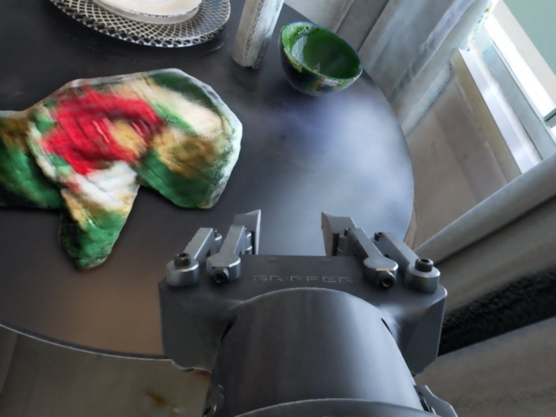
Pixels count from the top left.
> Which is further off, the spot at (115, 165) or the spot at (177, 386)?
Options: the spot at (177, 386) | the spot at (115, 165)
the spot at (177, 386)
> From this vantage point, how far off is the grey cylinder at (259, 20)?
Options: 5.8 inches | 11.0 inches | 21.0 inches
21.0 inches
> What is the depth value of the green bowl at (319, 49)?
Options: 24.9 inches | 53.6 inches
24.9 inches
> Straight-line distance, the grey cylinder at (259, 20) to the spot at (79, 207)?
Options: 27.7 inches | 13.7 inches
13.7 inches
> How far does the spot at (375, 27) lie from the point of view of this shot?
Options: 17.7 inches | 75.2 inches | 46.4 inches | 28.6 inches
28.6 inches
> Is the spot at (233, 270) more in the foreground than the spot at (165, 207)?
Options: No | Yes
Yes
